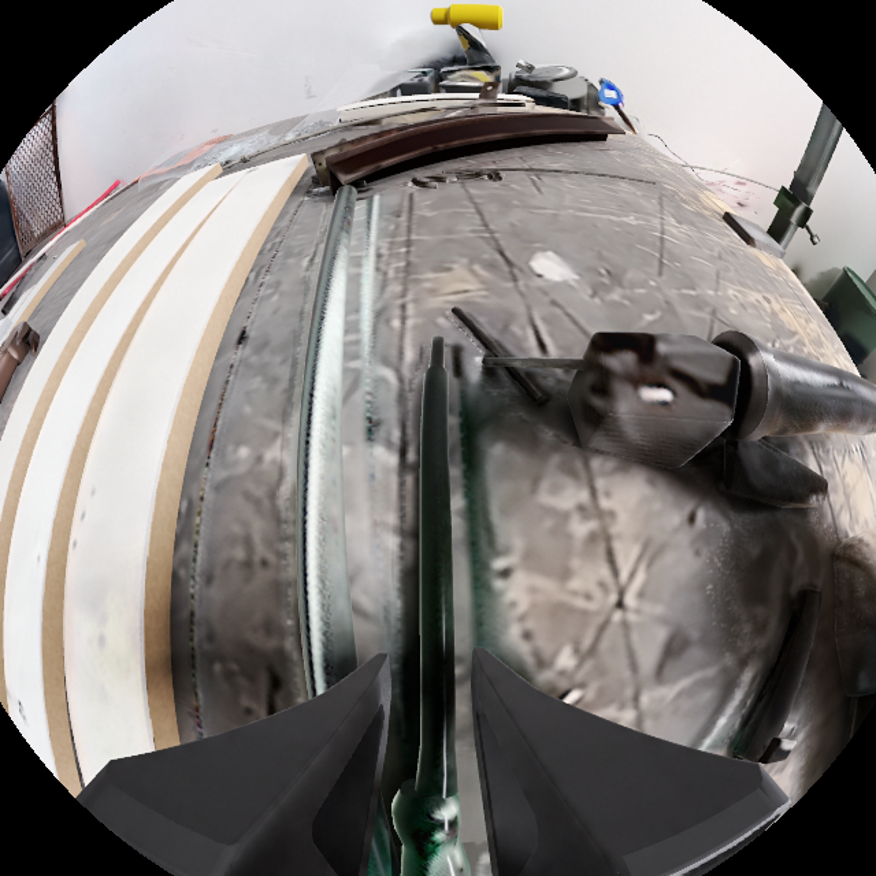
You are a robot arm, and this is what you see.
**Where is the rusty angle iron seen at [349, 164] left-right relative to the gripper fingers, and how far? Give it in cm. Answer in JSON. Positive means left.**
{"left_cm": 6.4}

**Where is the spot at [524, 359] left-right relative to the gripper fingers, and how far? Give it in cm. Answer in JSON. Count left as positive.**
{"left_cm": -3.3}

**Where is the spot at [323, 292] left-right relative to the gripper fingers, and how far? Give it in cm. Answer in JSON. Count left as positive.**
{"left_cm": 4.9}

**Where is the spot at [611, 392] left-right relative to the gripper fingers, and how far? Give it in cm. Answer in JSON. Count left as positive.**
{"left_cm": -5.5}

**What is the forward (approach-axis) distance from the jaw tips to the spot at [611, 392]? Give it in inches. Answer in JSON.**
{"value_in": 0.9}

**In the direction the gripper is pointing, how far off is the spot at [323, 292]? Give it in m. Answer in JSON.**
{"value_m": 0.069}

